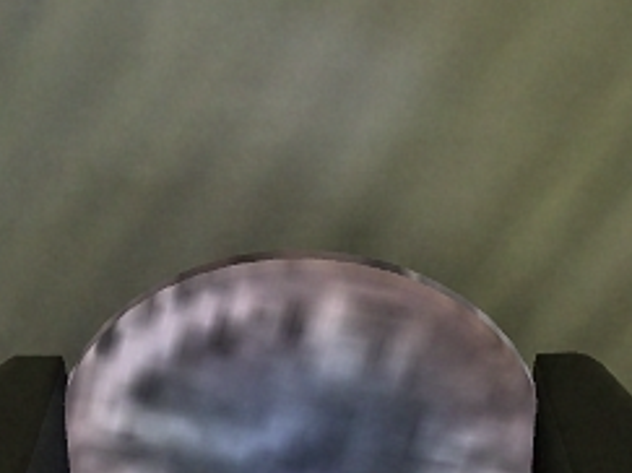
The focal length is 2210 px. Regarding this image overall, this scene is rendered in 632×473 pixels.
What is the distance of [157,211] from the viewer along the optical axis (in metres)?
0.14

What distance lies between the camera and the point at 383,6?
128mm

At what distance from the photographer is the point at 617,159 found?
5.31 inches

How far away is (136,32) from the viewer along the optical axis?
12.9 centimetres

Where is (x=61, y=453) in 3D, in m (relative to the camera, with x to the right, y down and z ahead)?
(-0.013, 0.011, 0.111)

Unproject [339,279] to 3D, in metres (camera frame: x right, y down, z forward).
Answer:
(0.001, 0.002, 0.107)

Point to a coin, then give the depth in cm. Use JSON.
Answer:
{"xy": [271, 391], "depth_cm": 11.2}

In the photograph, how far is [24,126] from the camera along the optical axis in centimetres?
13.3

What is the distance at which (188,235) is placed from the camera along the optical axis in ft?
0.45

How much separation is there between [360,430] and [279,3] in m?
0.03

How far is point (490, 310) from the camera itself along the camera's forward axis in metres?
0.14

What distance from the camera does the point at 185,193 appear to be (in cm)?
13.6
